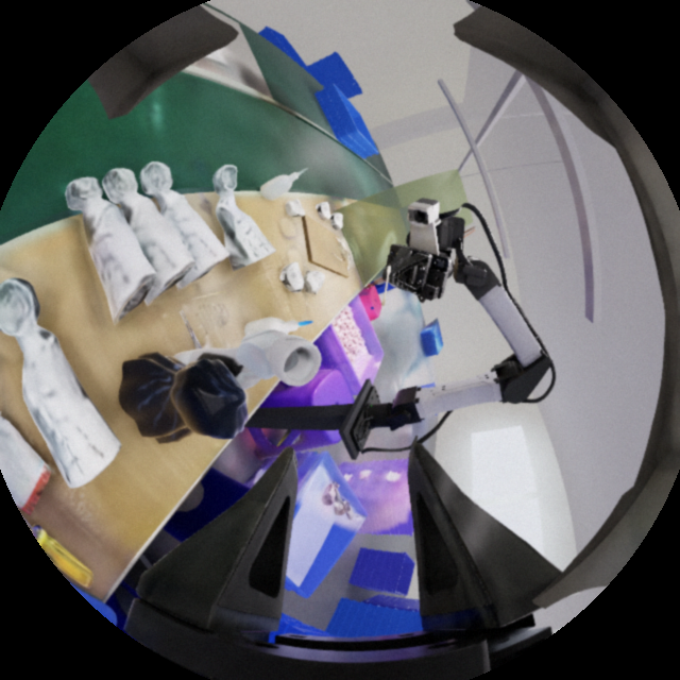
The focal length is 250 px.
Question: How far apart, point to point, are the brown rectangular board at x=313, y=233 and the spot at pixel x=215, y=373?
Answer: 51.8 cm

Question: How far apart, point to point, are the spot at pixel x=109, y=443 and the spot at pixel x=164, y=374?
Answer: 7.9 cm

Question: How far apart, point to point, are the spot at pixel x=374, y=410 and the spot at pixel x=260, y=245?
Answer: 45.4 cm

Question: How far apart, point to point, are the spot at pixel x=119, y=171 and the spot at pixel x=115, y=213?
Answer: 5.9 cm

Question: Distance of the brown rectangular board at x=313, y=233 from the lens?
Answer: 58.3 cm

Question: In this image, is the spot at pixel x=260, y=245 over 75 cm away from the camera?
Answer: nope

